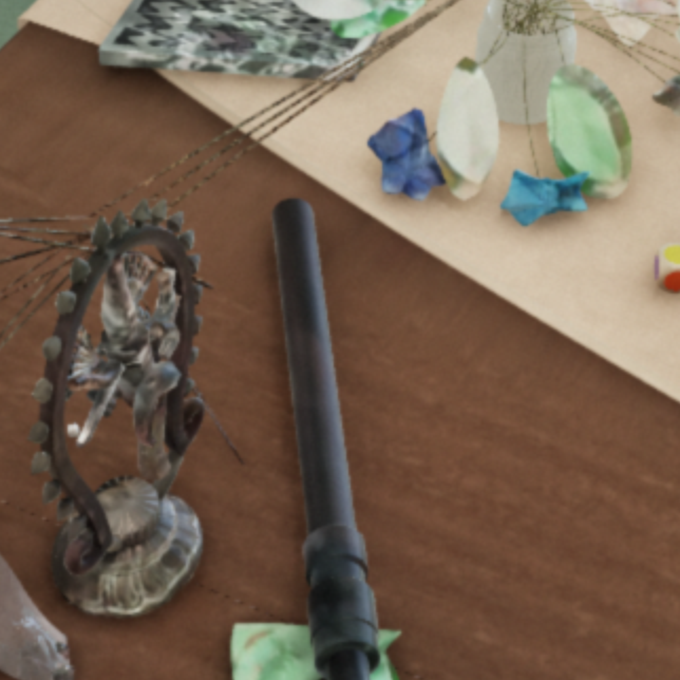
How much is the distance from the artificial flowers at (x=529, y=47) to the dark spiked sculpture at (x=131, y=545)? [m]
0.42

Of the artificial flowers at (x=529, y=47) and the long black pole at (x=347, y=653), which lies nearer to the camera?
long black pole

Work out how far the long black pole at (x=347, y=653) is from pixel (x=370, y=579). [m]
0.10

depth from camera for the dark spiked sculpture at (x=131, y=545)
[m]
1.06

